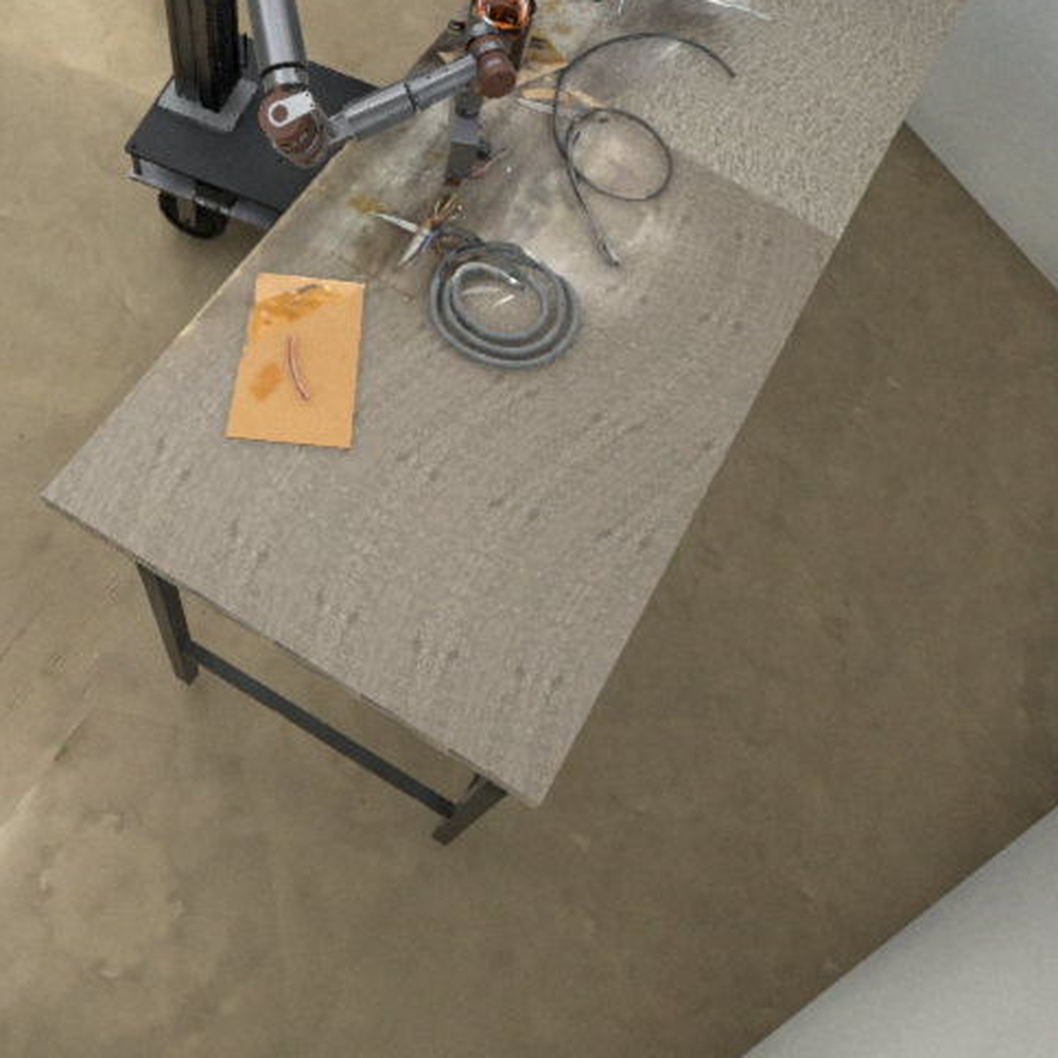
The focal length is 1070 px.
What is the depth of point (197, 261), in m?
2.880
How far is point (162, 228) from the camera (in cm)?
290.6
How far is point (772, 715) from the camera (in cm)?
259.7
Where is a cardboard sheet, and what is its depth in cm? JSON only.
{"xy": [324, 326], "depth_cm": 174.2}
